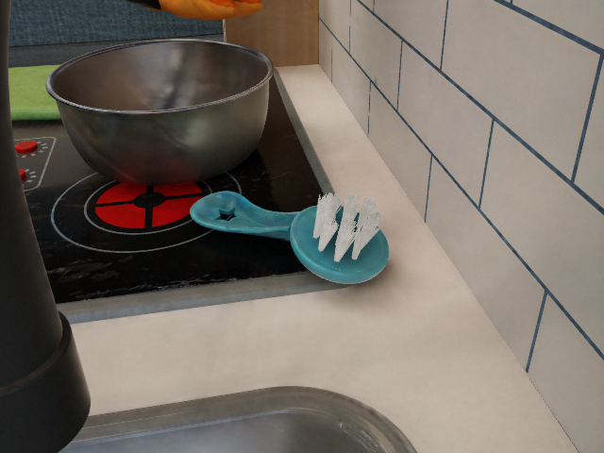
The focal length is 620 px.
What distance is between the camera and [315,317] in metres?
0.24

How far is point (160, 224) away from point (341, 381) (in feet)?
0.41

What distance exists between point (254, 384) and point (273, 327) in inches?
1.15

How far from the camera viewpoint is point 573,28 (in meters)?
0.16

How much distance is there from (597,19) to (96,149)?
0.23 m

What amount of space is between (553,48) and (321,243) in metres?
0.11

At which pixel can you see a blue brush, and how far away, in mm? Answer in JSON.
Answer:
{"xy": [337, 245], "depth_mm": 234}

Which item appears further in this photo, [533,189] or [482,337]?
[482,337]

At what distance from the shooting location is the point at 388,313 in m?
0.24

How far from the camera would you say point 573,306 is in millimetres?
179

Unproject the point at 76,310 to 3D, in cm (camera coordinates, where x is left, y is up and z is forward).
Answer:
(8.6, -3.2, 23.7)

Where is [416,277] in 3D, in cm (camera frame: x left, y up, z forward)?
(-4.8, -2.1, 25.7)

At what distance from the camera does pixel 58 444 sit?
10.0 cm

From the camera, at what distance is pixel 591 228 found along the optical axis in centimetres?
16.6

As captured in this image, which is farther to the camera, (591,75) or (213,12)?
(213,12)

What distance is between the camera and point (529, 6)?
18.3 centimetres

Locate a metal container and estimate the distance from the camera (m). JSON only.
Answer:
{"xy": [131, 121], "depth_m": 0.283}

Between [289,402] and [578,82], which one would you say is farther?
[289,402]

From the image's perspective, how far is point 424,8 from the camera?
26.5cm
